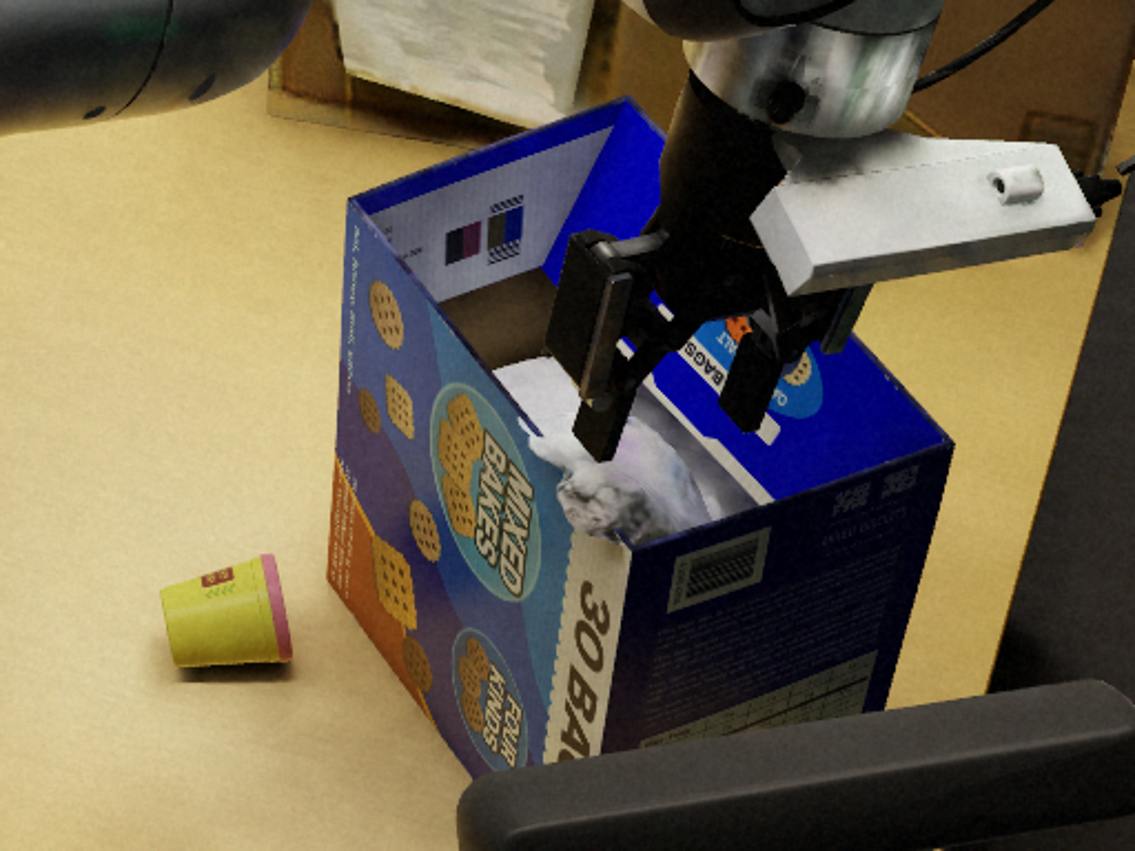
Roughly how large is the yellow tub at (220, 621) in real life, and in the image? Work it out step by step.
Real span ~ 4.9 cm
Edges: (166, 629), (269, 608)
Span in pixels = sqrt((269 - 166)**2 + (629 - 608)**2) = 105 px
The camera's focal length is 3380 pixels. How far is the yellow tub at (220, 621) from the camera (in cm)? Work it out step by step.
Distance = focal length * real span / span in pixels = 3380 * 4.9 / 105 = 157.7 cm
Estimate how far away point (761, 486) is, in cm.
148.5
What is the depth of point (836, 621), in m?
1.460
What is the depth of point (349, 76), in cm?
187.2
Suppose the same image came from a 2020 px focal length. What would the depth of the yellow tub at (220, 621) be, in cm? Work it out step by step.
Distance = focal length * real span / span in pixels = 2020 * 4.9 / 105 = 94.3 cm
